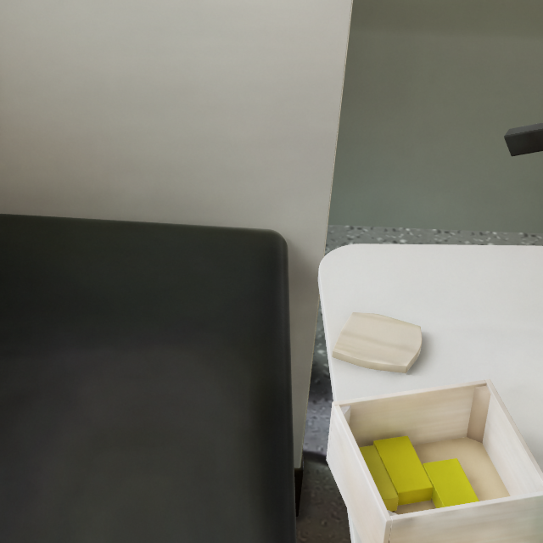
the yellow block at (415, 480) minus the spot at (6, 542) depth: -0.9 ft.
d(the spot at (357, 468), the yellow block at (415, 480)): 0.2 ft.
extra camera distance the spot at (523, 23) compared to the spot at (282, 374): 5.3 ft.
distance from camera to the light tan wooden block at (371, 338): 5.0 ft.
